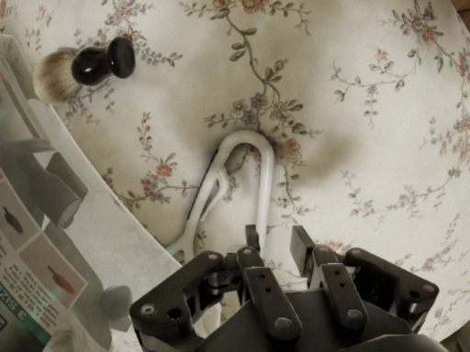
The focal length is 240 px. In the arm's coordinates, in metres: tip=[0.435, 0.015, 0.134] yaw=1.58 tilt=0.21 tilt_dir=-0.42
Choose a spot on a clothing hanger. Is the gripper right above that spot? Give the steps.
Clothing hanger: pixel (258, 141)
Going straight down, the gripper lands at: (269, 205)
Error right in the picture: about -0.014 m
Error up in the picture: about 0.060 m
Picture right, in the arm's axes = (cos(yaw), sin(yaw)) = (cos(1.58), sin(1.58)) = (-0.009, 1.000)
Picture up, in the arm's axes = (-sin(yaw), cos(yaw)) = (-1.000, -0.009)
Move = error right * picture right + error up * picture up = -0.014 * (-0.009, 1.000) + 0.060 * (-1.000, -0.009) = (-0.060, -0.015) m
Target = tip + move = (0.435, 0.015) + (-0.060, -0.015) = (0.375, 0.000) m
Length of the move = sqrt((-0.060)^2 + (-0.015)^2) = 0.062 m
Lined up (within 0.02 m)? 0.062 >= 0.02, so no
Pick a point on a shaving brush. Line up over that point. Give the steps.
Shaving brush: pixel (71, 72)
Going straight down, the gripper lands at: (269, 205)
Error right in the picture: about -0.173 m
Error up in the picture: about 0.123 m
Picture right, in the arm's axes = (cos(yaw), sin(yaw)) = (cos(1.58), sin(1.58)) = (-0.009, 1.000)
Picture up, in the arm's axes = (-sin(yaw), cos(yaw)) = (-1.000, -0.009)
Move = error right * picture right + error up * picture up = -0.173 * (-0.009, 1.000) + 0.123 * (-1.000, -0.009) = (-0.121, -0.174) m
Target = tip + move = (0.435, 0.015) + (-0.121, -0.174) = (0.314, -0.159) m
Length of the move = sqrt((-0.121)^2 + (-0.174)^2) = 0.212 m
Lined up before moving (within 0.02 m)? 0.212 >= 0.02, so no
